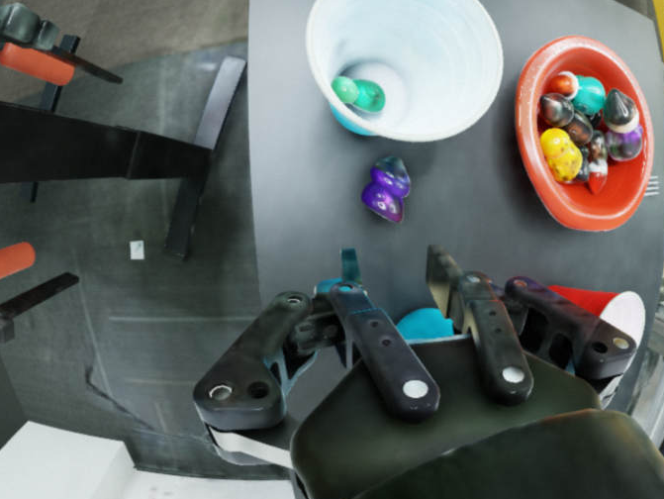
sensor-to-blue cup seen at (384, 45) distance - 0.214 metres
lens-to-small toys seen at (616, 117) distance - 0.205 metres
estimated 3D distance, the small green toy seen at (352, 92) to the purple toy seen at (391, 176) - 0.066 metres
pixel (211, 149) or the black figurine seen at (560, 105) farther away - pixel (211, 149)
the purple toy seen at (391, 176) observed depth - 0.242 metres
camera-to-small green toy seen at (352, 92) distance - 0.218 metres
pixel (105, 207) observed depth - 0.941 metres
camera-to-pixel (208, 206) distance - 0.965 metres
